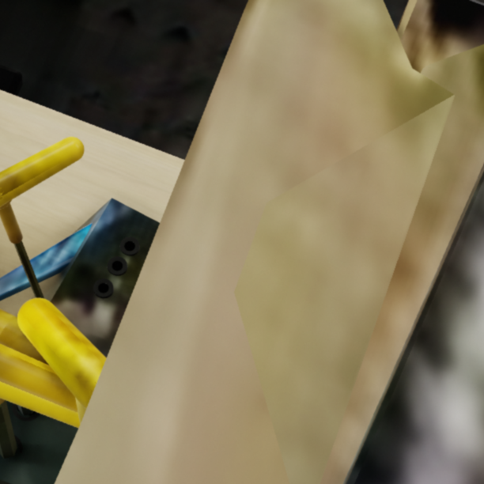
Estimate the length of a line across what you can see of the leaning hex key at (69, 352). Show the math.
True size: about 1.9 cm
Endpoints: (49, 365), (89, 340)
Size in the image = sqrt((89 - 49)^2 + (365 - 340)^2) = 47 px
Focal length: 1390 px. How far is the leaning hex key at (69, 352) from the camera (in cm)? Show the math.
Distance = focal length * true size / size in the image = 1390 * 1.9 / 47 = 56.2 cm
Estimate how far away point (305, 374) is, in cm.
44.0
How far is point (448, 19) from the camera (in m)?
0.50
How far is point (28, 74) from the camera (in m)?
1.84
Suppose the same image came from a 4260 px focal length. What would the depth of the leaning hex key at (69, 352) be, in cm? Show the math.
Distance = focal length * true size / size in the image = 4260 * 1.9 / 47 = 172.2 cm
